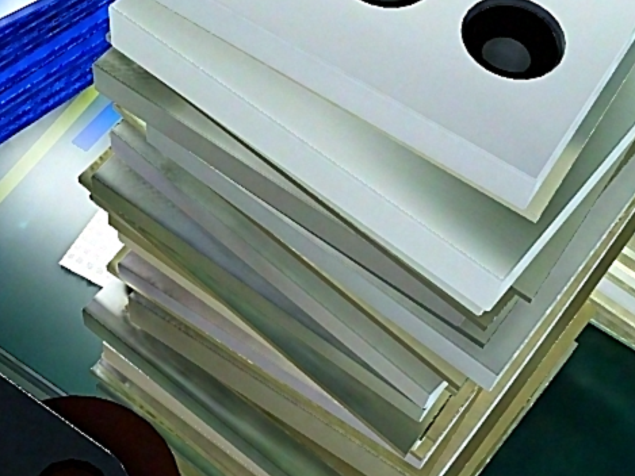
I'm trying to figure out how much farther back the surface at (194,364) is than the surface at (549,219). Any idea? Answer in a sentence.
The surface at (194,364) is 272 mm farther back.
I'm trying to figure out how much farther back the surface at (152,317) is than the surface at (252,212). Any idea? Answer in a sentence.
The surface at (152,317) is 151 mm farther back.
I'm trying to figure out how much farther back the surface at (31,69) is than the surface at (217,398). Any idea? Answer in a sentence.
The surface at (31,69) is 337 mm farther back.
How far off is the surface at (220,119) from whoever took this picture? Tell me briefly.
Estimated at 586 mm.
